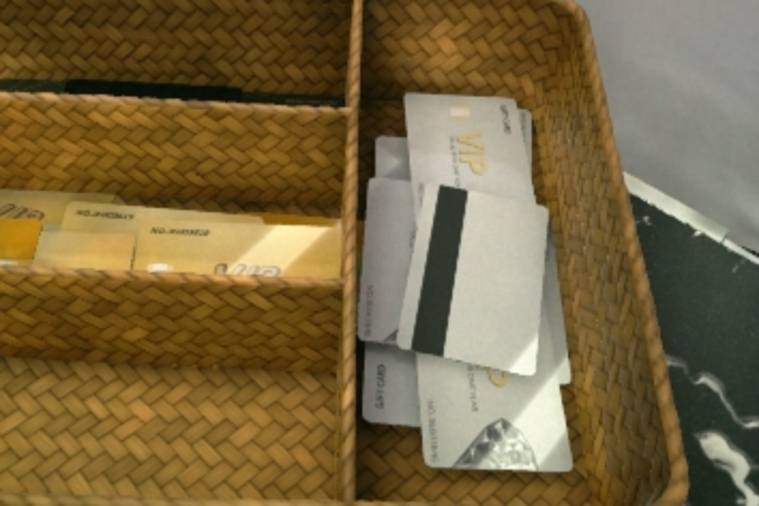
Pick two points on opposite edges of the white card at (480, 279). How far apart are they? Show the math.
Physical span ≈ 5.4 cm
Edges: (409, 266), (542, 291)
Span in the image = √((542 − 409)² + (291 − 266)²) = 135 px
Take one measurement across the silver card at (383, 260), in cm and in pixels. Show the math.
Physical span ≈ 2.0 cm
Edges: (362, 259), (411, 263)
Span in the image = √((411 − 362)² + (263 − 259)²) = 49 px
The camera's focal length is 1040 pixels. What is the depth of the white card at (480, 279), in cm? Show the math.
Depth = focal length × physical span ÷ span in the image = 1040 × 5.4 ÷ 135 = 41.6 cm
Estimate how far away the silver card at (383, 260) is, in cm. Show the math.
Depth = focal length × physical span ÷ span in the image = 1040 × 2.0 ÷ 49 = 42.4 cm
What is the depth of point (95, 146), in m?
0.436
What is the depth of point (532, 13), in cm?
47.4
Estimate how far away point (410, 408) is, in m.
0.388
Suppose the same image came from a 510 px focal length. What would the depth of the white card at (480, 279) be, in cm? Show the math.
Depth = focal length × physical span ÷ span in the image = 510 × 5.4 ÷ 135 = 20.4 cm
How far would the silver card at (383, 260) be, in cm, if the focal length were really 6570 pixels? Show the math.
Depth = focal length × physical span ÷ span in the image = 6570 × 2.0 ÷ 49 = 268.2 cm
